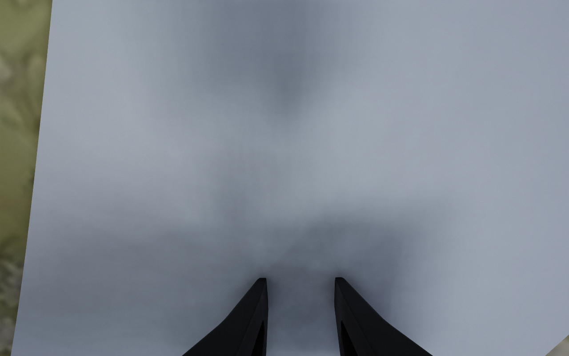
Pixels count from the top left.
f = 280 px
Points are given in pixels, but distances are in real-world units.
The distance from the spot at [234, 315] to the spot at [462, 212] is 80 millimetres.
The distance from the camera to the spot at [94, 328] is 116 millimetres.
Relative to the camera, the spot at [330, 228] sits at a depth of 98 millimetres.
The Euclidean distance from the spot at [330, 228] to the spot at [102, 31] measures 90 millimetres.
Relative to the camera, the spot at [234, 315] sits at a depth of 77 millimetres.
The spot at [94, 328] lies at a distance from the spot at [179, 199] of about 73 millimetres.
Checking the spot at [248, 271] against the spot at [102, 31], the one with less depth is the spot at [102, 31].
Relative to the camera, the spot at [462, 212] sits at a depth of 95 millimetres.
